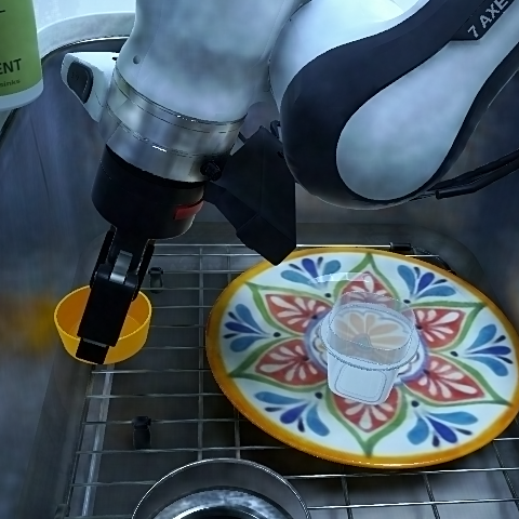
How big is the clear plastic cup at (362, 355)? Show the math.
Real span ≈ 8.4 cm
Edge pixels: (348, 398), (383, 295)
Span in pixels = √((383 - 348)² + (398 - 295)²) = 109 px
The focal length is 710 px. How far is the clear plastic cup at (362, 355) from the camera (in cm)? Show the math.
Distance = focal length · real span / span in pixels = 710 · 8.4 / 109 = 54.7 cm
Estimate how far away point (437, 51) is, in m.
0.346
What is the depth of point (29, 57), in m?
0.436
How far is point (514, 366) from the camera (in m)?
0.581
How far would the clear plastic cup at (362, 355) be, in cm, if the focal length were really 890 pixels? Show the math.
Distance = focal length · real span / span in pixels = 890 · 8.4 / 109 = 68.6 cm
